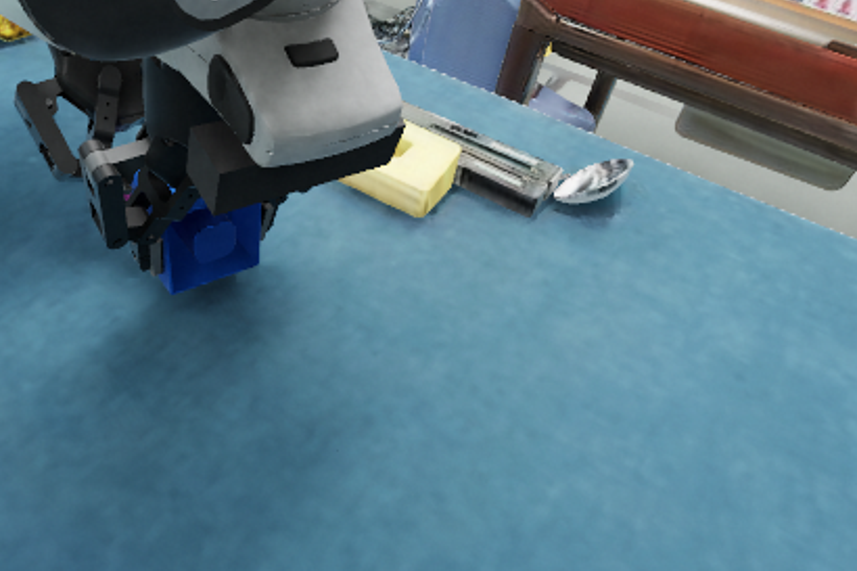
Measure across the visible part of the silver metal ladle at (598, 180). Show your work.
True span ≈ 6.5 cm
Endpoints: (554, 196), (630, 169)
Apparent span = √((630 − 554)² + (196 − 169)²) = 81 px
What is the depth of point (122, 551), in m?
0.325
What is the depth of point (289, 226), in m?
0.514
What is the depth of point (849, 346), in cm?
50.0
